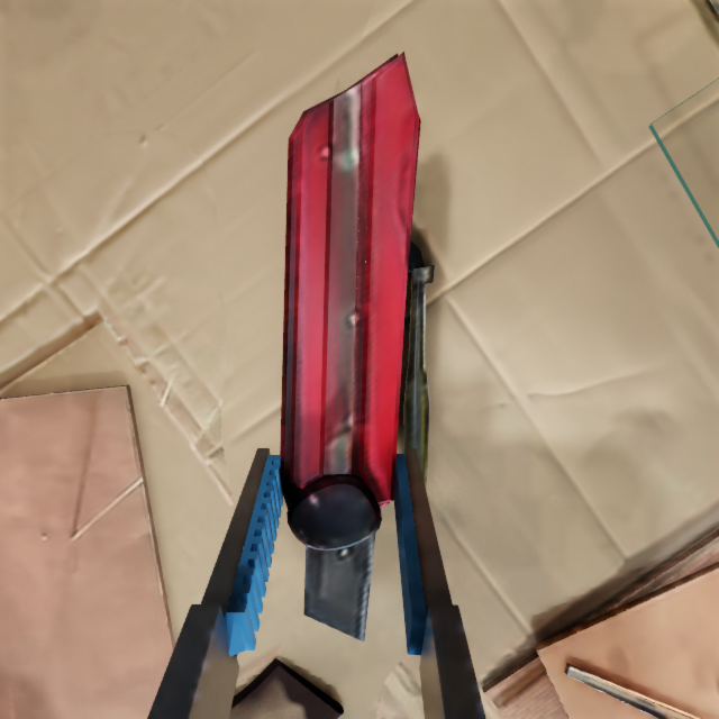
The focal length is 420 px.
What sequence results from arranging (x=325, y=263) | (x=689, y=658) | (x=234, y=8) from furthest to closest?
(x=689, y=658), (x=234, y=8), (x=325, y=263)

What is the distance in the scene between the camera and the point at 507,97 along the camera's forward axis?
0.199 meters

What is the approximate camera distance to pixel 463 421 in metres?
0.217

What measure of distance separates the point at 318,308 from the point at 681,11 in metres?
0.232

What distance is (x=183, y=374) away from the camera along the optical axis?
21.7cm

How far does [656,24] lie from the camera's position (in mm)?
194

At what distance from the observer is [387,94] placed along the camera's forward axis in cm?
10.8

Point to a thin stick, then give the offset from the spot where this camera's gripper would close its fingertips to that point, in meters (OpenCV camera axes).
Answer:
[616,690], offset (0.143, 0.140, 0.089)

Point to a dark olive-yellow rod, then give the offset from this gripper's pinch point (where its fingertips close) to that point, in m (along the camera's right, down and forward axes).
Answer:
(415, 392), offset (0.034, -0.019, 0.074)

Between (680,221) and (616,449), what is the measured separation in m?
0.118

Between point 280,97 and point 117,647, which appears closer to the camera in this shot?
point 280,97

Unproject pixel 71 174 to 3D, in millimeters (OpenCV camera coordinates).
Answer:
(-143, -92, 207)

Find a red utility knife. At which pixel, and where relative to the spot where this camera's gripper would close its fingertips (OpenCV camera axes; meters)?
(330,461), offset (-0.002, -0.005, -0.007)

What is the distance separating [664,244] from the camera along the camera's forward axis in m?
0.205

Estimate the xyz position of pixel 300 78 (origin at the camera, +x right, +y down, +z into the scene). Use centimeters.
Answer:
(-2.8, -13.5, 20.0)

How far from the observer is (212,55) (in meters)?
0.199

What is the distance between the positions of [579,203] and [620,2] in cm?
9.1

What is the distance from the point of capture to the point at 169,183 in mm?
206

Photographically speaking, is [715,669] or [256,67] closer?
[256,67]

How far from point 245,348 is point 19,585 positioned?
0.597 feet
